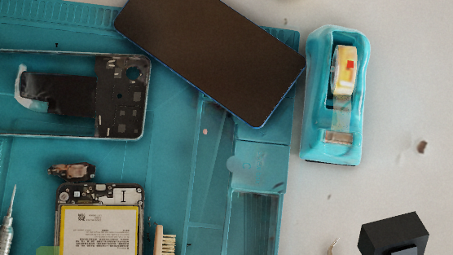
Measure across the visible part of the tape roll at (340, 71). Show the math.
Actual size ≈ 3.7 cm
Edge pixels: (343, 45), (343, 89)
Size in the image = 89 - 45 = 44 px
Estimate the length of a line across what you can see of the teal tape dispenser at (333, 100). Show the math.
Actual size ≈ 12.0 cm
Edge pixels: (328, 163), (340, 26)
Size in the image = √((340 - 328)² + (163 - 26)²) = 138 px
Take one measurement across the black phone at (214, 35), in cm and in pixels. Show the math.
Actual size ≈ 7.7 cm
Edge pixels: (184, 79), (233, 9)
Size in the image = √((233 - 184)² + (79 - 9)²) = 85 px
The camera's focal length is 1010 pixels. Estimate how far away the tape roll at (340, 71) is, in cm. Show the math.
Depth = focal length · actual size / size in the image = 1010 · 3.7 / 44 = 84.9 cm
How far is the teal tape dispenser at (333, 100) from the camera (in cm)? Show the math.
Depth = focal length · actual size / size in the image = 1010 · 12.0 / 138 = 87.8 cm
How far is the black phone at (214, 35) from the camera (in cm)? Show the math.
Depth = focal length · actual size / size in the image = 1010 · 7.7 / 85 = 91.5 cm
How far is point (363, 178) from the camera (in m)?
0.89
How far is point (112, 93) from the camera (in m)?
0.89
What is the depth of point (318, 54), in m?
0.87
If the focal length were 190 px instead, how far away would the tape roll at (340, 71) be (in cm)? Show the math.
Depth = focal length · actual size / size in the image = 190 · 3.7 / 44 = 16.0 cm
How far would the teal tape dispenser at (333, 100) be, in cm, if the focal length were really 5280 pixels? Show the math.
Depth = focal length · actual size / size in the image = 5280 · 12.0 / 138 = 459.1 cm
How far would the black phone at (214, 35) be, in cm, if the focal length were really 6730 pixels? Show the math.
Depth = focal length · actual size / size in the image = 6730 · 7.7 / 85 = 609.7 cm
